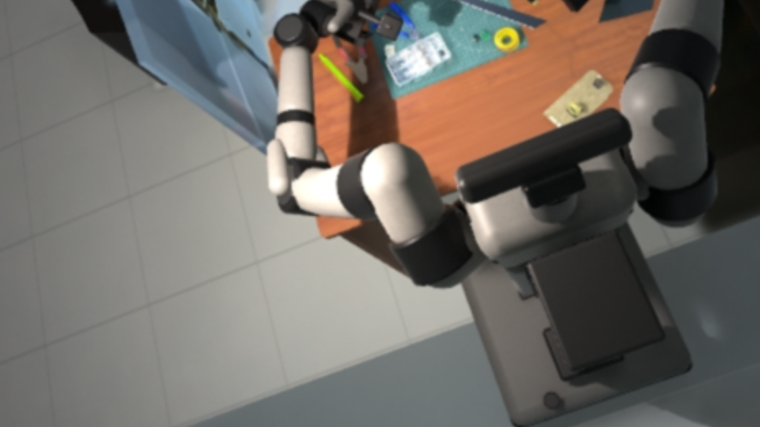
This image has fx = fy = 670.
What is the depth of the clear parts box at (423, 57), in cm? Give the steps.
Actual span ≈ 13.1 cm
Endpoints: (391, 75), (446, 45)
Span in pixels = √((446 − 391)² + (75 − 45)²) = 63 px
Depth = focal length × actual span ÷ span in pixels = 670 × 13.1 ÷ 63 = 139.3 cm
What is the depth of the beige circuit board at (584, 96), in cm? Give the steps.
Actual span ≈ 13.3 cm
Endpoints: (554, 124), (604, 79)
Span in pixels = √((604 − 554)² + (124 − 79)²) = 67 px
Depth = focal length × actual span ÷ span in pixels = 670 × 13.3 ÷ 67 = 133.0 cm
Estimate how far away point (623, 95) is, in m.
0.730
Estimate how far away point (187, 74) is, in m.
1.504
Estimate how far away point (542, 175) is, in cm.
66.9
